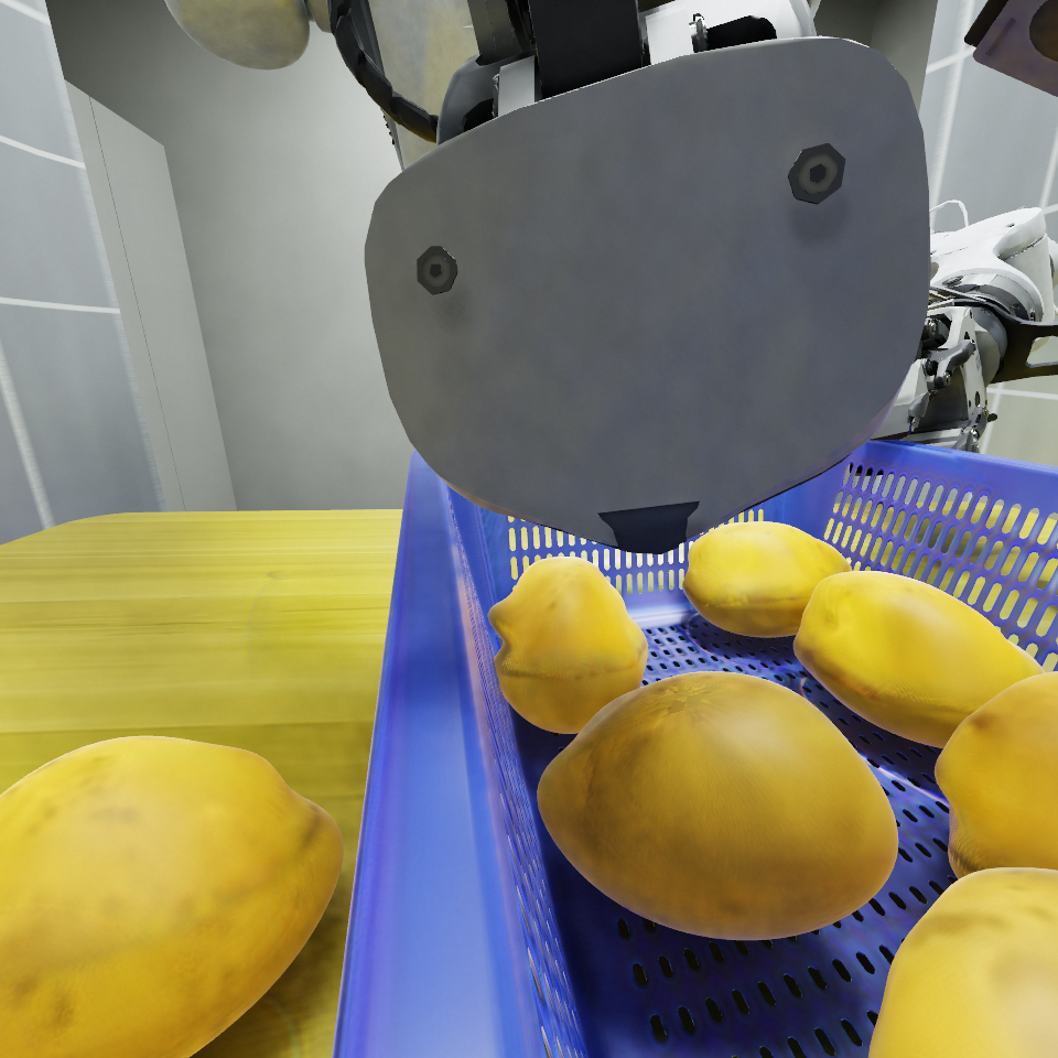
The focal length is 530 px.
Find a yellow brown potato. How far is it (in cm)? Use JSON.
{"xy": [768, 857], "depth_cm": 10.3}
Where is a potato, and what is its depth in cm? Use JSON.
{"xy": [543, 676], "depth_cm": 18.8}
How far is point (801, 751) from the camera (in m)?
0.11
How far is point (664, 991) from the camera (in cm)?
13.3
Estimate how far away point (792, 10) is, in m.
0.06
